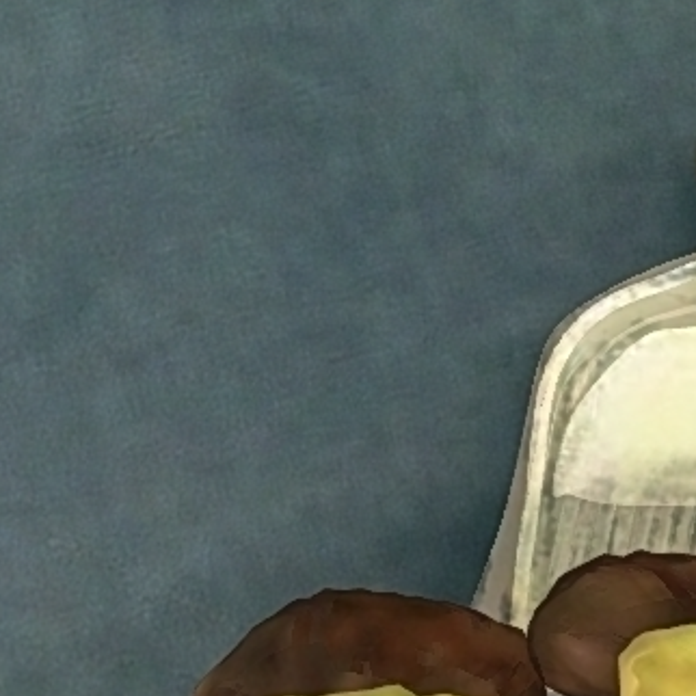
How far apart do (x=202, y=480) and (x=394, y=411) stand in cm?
7.0

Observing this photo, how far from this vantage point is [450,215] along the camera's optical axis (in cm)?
20.6

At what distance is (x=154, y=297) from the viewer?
0.770 ft

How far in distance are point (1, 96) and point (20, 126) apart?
0.015 m

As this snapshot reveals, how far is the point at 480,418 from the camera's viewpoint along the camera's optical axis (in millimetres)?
190

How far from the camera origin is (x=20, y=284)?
0.824ft

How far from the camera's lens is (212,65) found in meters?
0.245

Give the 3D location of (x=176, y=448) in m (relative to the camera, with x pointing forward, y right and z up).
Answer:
(0.222, -0.051, -0.037)

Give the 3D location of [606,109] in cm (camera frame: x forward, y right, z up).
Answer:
(19.4, 9.9, 8.9)

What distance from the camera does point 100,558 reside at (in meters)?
0.223

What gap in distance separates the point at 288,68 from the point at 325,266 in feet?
0.261

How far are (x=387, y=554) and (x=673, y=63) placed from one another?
0.209 m

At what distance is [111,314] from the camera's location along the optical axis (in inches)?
9.39

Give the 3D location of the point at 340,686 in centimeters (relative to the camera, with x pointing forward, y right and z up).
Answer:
(6.1, 0.1, -3.7)

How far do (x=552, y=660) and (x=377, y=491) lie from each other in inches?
5.54

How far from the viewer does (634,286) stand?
140 millimetres

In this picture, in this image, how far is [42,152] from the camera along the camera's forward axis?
259mm
